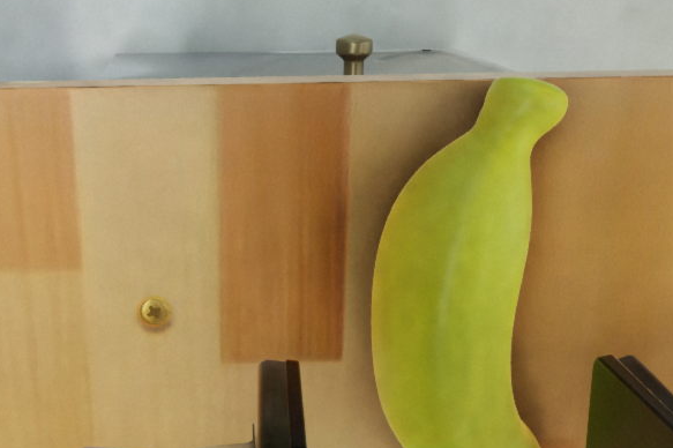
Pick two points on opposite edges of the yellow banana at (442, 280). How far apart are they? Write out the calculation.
Actual span: about 3.1 cm
Edge pixels: (374, 276), (520, 286)
Span in pixels = sqrt((520 - 374)^2 + (286 - 276)^2) = 146 px
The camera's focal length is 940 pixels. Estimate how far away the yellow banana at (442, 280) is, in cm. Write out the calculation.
Distance = focal length * actual span / span in pixels = 940 * 3.1 / 146 = 20.0 cm
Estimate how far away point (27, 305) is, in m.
0.216
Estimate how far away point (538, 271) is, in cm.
21.9
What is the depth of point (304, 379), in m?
0.226
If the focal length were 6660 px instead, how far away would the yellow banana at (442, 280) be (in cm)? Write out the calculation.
Distance = focal length * actual span / span in pixels = 6660 * 3.1 / 146 = 141.4 cm
